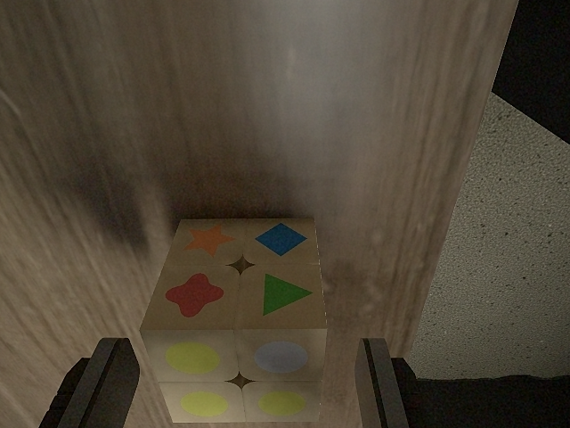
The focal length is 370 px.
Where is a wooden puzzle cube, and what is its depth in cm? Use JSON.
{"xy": [223, 283], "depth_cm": 11.0}
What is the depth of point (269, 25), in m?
0.100
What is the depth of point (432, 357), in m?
1.638
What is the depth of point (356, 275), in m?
0.154
